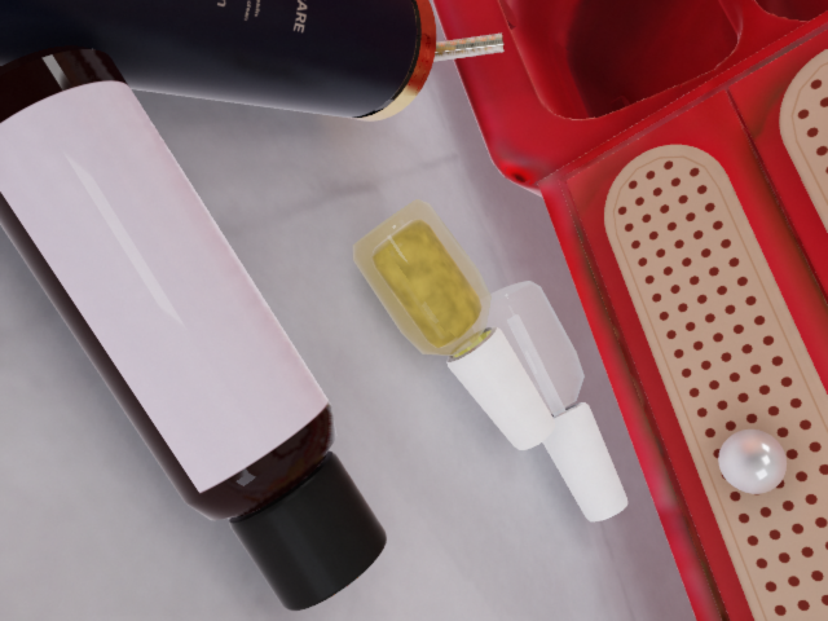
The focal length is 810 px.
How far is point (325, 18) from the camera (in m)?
0.179
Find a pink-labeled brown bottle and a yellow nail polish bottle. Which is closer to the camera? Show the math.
Pink-labeled brown bottle: pixel (198, 418), depth ≈ 12.6 cm
Yellow nail polish bottle: pixel (444, 276), depth ≈ 20.7 cm
Comparison: 12.6 < 20.7
Closer to the camera: pink-labeled brown bottle
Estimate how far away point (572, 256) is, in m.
0.259
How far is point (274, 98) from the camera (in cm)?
18.9
